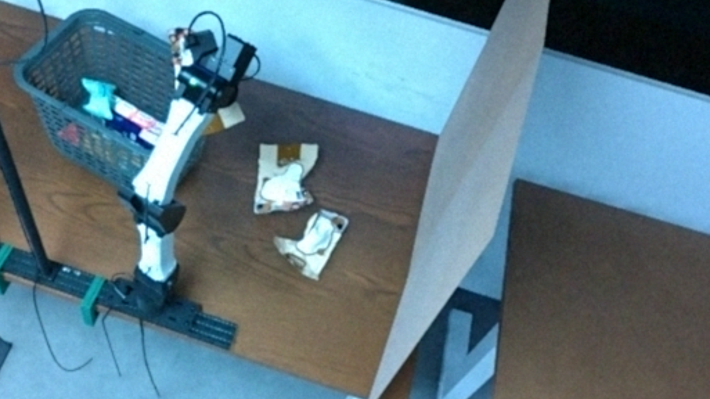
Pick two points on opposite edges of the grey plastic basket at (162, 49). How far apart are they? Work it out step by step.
Actual size ≈ 36.3 cm
Edges: (60, 152), (132, 24)
Apparent size = √((132 - 60)² + (152 - 24)²) = 147 px
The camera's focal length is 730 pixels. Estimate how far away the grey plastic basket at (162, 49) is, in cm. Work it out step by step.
Distance = focal length · actual size / apparent size = 730 · 36.3 / 147 = 180.3 cm
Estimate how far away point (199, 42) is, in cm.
135.1
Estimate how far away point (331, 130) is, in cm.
201.3
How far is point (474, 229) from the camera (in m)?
1.102
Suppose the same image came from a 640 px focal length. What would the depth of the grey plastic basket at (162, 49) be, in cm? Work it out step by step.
Distance = focal length · actual size / apparent size = 640 · 36.3 / 147 = 158.0 cm
